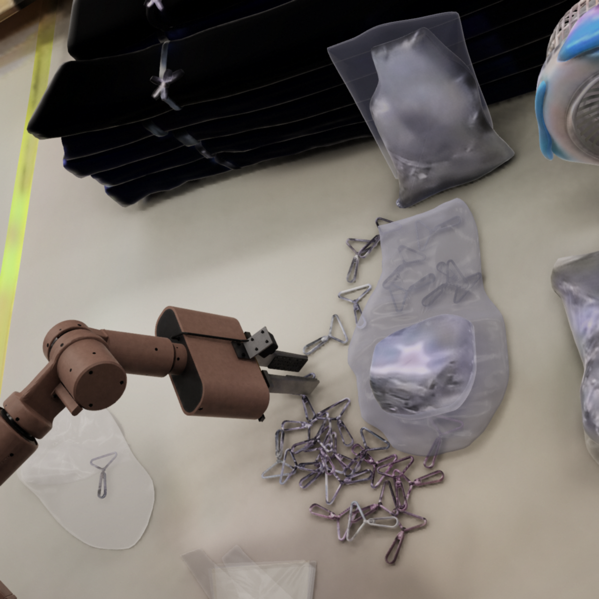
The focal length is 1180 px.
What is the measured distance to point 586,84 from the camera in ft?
3.87

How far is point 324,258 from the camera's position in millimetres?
1586

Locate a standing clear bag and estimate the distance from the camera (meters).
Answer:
[415,69], 1.397 meters

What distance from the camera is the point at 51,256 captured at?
74.67 inches

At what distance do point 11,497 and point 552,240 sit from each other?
2.821 ft

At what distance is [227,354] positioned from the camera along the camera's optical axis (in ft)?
4.58

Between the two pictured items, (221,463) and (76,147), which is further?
(76,147)

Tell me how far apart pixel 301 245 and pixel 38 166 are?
0.62 m

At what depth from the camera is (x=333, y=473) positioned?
1424 mm

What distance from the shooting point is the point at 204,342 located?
1389mm

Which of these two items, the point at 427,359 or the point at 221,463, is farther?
the point at 221,463

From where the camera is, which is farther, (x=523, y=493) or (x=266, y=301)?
(x=266, y=301)

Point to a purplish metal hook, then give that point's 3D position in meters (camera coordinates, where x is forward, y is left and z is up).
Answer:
(400, 537), at (1.338, -0.115, -0.271)

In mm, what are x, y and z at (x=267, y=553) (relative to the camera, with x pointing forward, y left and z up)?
(1431, 39, -310)

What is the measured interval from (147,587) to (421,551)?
1.279 ft

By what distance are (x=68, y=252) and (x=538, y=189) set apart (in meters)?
0.79

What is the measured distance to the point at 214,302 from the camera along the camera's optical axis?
1.66 m

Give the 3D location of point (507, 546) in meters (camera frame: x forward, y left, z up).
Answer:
(1.271, -0.225, -0.267)

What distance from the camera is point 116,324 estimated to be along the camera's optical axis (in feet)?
5.73
